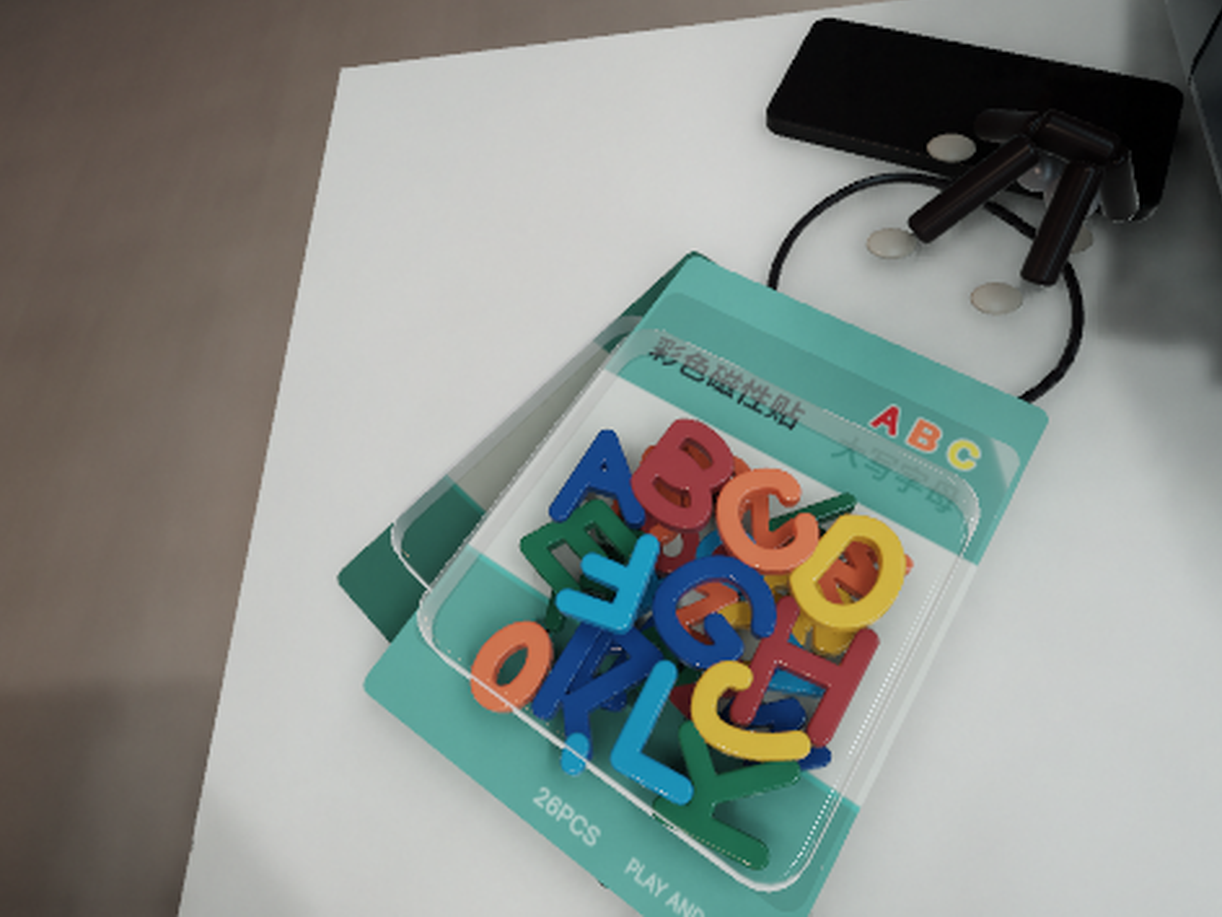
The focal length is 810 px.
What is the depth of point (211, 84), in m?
1.638
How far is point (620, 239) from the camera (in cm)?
34.5
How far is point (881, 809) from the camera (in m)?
0.230
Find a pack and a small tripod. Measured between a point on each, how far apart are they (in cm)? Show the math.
Pack: pixel (697, 643), depth ≈ 21.6 cm
Small tripod: pixel (1073, 156), depth ≈ 28.7 cm
Offset in the image plane ≈ 20.5 cm
Depth offset = 28.7 − 21.6 = 7.1 cm
Total distance = √(offset in the image plane² + depth offset²) = √(20.5² + 7.1²) = 21.7 cm
